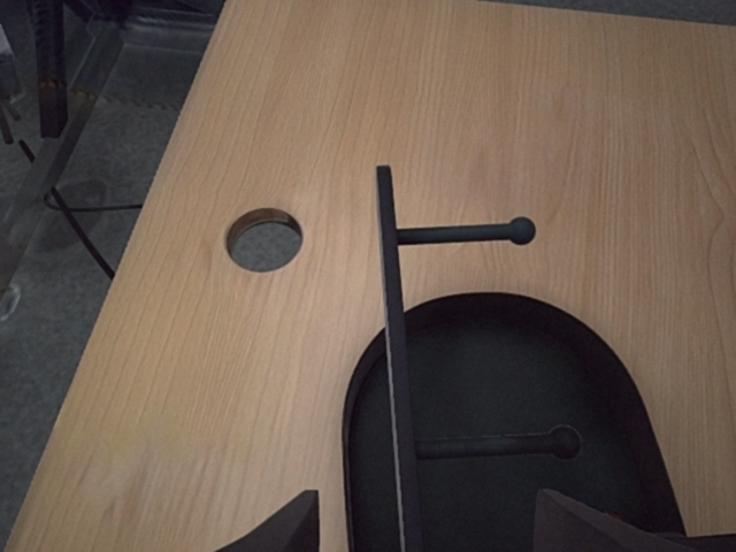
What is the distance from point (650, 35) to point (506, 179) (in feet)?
0.619

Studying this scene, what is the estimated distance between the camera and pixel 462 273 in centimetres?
39.5

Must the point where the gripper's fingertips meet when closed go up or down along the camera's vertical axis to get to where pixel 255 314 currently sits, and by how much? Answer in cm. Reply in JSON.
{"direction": "up", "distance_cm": 2.4}

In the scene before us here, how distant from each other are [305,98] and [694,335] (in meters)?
0.305

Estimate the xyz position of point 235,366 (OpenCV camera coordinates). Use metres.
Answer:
(-0.077, 0.052, 0.367)

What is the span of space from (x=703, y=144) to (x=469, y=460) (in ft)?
0.926

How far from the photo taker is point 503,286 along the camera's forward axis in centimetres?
39.0

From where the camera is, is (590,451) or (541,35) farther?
(541,35)

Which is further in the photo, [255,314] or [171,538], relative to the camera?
[255,314]

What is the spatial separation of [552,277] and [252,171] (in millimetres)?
211

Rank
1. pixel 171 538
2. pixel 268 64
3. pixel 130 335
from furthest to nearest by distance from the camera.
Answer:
pixel 268 64 → pixel 130 335 → pixel 171 538

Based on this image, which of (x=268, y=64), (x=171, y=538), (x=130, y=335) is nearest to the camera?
(x=171, y=538)

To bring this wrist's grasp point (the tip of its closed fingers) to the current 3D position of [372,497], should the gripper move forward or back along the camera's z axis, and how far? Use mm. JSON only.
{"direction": "forward", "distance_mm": 205}

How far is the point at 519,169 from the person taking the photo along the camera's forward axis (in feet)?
1.422

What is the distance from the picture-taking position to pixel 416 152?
1.448ft

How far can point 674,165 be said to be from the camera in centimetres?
43.4

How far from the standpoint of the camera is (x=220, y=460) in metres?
0.341

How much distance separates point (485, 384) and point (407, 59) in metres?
0.263

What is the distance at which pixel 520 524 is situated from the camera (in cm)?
32.2

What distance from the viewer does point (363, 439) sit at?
343 mm

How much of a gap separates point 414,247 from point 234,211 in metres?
0.122

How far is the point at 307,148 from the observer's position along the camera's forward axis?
44.4 cm

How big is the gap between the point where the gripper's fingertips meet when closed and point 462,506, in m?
0.218

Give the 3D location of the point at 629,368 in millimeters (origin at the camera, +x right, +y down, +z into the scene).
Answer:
(151, 53, 364)

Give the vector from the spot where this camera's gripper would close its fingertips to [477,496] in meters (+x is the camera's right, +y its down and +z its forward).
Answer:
(0.046, 0.067, 0.205)

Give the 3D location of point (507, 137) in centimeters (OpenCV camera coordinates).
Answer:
(9.9, -9.8, 44.7)

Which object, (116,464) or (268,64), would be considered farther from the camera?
(268,64)
